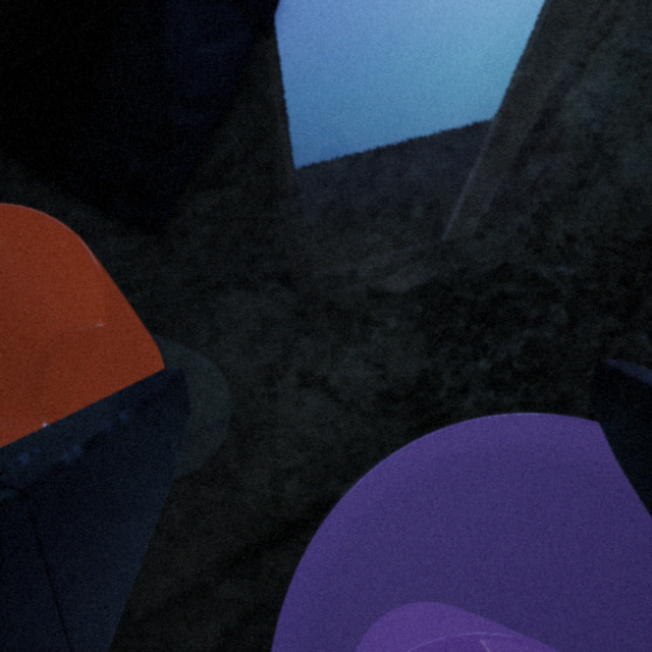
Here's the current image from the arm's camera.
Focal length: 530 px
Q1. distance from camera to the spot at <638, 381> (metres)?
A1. From the viewpoint of this photo, the spot at <638, 381> is 0.095 m away.

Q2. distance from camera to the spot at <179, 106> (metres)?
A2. From the viewpoint of this photo, the spot at <179, 106> is 0.257 m away.

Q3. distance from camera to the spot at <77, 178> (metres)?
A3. From the viewpoint of this photo, the spot at <77, 178> is 0.248 m away.

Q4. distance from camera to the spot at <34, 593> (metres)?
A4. From the viewpoint of this photo, the spot at <34, 593> is 0.064 m away.

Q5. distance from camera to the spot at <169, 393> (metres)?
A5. From the viewpoint of this photo, the spot at <169, 393> is 0.100 m away.

